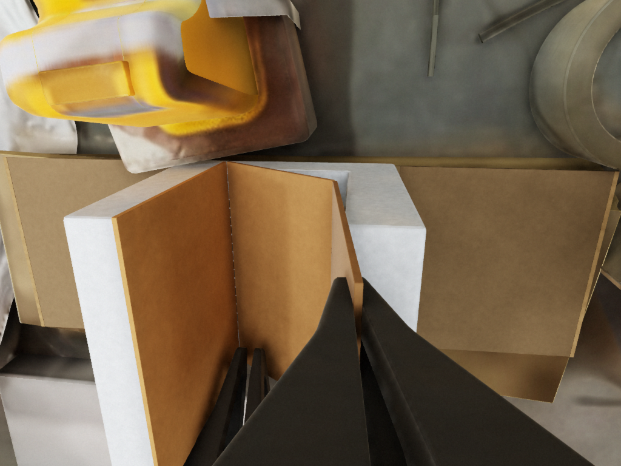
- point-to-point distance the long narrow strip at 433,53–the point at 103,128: 9.2 inches
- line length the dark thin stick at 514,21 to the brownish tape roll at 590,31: 2.0 inches
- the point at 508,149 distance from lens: 11.2 inches
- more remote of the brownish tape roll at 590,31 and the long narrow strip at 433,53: The long narrow strip
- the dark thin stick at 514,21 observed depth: 10.1 inches
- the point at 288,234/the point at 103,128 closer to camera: The point at 288,234
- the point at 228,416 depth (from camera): 8.5 inches
